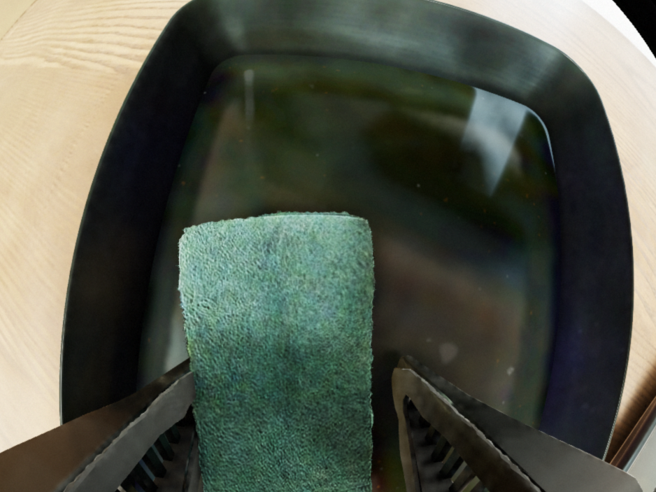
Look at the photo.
[INFO] the surface at (522, 75) offset from gripper (L/R) (cm; positive means right): 10.1
[INFO] closer_to_gripper the surface at (77, 88) or the surface at (157, 350): surface at (157, 350)
[INFO] the surface at (522, 75) forward offset from the jaw tips along the approach axis (cm): 5.5
